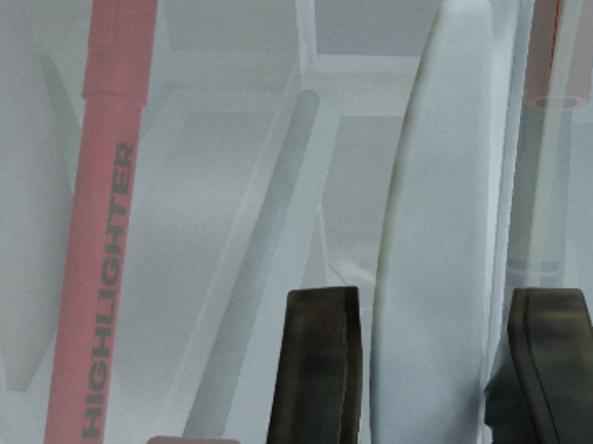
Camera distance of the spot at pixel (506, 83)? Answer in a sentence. That's 7.8 centimeters.
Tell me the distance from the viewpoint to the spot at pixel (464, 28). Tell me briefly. About 6.6 centimeters.
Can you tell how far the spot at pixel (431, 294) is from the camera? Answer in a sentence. It's roughly 7.7 centimeters from the lens.
